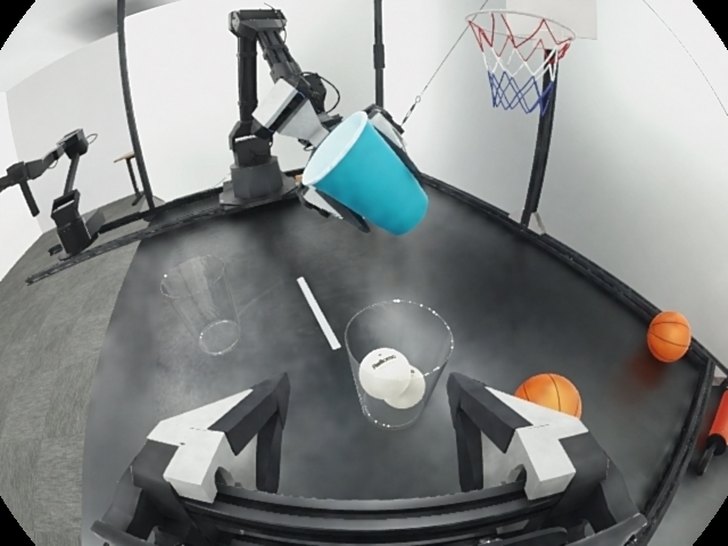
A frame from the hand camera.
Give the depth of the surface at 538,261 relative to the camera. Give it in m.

0.436

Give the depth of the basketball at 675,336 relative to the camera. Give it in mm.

205

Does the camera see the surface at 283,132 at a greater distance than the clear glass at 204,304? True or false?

true

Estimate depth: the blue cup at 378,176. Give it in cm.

25.5

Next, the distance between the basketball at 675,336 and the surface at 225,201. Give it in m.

0.856

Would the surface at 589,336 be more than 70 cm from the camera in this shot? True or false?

false

